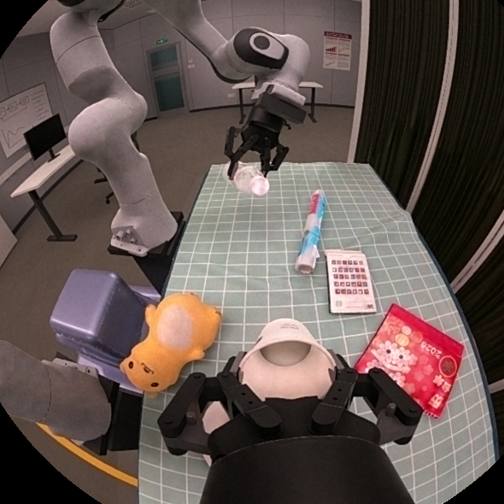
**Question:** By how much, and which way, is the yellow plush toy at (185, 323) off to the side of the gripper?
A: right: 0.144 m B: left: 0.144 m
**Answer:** B

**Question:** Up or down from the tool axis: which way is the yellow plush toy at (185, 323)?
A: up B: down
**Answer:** B

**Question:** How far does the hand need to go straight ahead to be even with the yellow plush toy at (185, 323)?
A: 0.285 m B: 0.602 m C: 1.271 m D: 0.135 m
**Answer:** D

